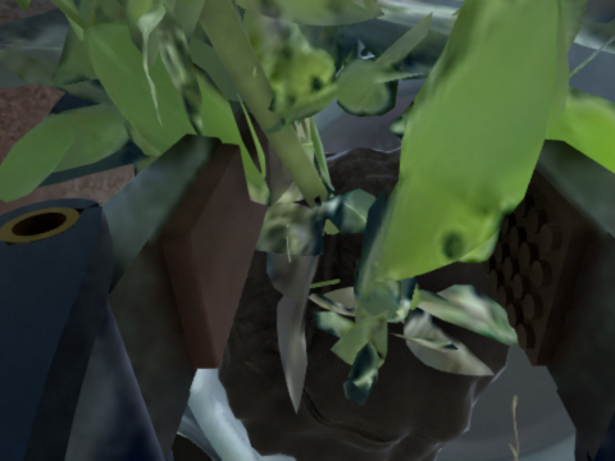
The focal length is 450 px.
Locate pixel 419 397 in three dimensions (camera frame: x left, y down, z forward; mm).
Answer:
(-30, 45, 120)

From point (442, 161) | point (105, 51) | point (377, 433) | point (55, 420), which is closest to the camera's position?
point (55, 420)

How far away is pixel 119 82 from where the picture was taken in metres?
0.074

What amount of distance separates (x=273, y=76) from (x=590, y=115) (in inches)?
1.86

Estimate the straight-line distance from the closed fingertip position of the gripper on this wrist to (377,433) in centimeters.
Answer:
7.6

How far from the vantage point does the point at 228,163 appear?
64 millimetres

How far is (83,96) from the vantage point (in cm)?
8.6

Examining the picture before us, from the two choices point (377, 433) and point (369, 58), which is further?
point (377, 433)

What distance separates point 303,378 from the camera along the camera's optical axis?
0.095m

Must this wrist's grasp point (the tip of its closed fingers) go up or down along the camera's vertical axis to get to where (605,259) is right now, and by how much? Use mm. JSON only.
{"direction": "down", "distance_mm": 21}

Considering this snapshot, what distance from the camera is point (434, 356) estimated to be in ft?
0.317

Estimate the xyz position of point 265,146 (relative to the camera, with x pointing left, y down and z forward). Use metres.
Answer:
(0.009, -0.017, 0.094)

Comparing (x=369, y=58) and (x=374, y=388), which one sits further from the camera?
(x=374, y=388)

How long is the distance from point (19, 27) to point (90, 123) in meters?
0.018

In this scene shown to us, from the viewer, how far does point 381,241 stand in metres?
0.063

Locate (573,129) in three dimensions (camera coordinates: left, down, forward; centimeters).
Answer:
(-3.8, -1.4, 6.2)

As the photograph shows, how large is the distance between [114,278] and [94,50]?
0.049 metres

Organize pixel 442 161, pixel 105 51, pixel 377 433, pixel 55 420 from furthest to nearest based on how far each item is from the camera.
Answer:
pixel 377 433, pixel 105 51, pixel 442 161, pixel 55 420

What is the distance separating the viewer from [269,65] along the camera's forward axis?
7.3 centimetres

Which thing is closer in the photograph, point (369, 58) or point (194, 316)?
point (194, 316)

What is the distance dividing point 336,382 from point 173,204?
82 millimetres

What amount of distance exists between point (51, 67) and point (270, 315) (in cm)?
7.6

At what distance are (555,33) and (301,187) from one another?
68mm

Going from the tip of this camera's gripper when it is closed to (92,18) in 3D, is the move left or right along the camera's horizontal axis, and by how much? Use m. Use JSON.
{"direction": "left", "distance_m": 0.047}

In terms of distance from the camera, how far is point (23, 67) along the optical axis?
0.082 m

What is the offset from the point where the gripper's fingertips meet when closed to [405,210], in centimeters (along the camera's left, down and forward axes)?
(-0.1, 1.6, -4.3)

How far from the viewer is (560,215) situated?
0.046 meters
